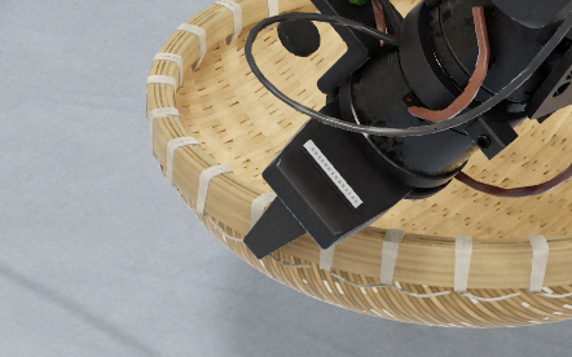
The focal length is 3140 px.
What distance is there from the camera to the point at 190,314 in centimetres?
161.9

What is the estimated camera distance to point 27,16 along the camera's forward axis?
73.55 inches

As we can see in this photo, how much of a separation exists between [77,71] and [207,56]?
350mm

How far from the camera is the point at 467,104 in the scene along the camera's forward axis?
1186 millimetres

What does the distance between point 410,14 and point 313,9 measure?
30.6 cm

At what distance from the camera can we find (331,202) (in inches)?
48.24

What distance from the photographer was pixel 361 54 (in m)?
1.23

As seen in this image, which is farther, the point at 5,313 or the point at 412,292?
the point at 5,313

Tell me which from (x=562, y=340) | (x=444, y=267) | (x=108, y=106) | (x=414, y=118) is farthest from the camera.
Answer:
(x=108, y=106)

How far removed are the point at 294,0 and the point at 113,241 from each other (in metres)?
0.23

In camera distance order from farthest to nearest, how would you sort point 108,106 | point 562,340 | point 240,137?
point 108,106
point 562,340
point 240,137

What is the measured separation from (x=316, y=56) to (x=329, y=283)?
0.745 feet

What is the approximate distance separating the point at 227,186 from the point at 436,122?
6.04 inches

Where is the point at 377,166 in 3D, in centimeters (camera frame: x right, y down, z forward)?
(3.6, -0.5, 123.5)

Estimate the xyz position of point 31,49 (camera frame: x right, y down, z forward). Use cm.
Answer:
(-14.9, -7.5, 183.6)

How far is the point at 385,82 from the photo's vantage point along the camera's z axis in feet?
4.00

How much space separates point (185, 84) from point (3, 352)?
21.0 centimetres

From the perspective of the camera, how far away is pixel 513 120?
3.968 ft

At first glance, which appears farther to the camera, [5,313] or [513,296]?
[5,313]

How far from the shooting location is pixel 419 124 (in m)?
1.22

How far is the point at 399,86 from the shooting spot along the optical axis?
1214mm

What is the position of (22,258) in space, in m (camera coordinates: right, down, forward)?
(-0.139, 0.042, 1.661)

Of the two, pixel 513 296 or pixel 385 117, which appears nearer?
pixel 385 117
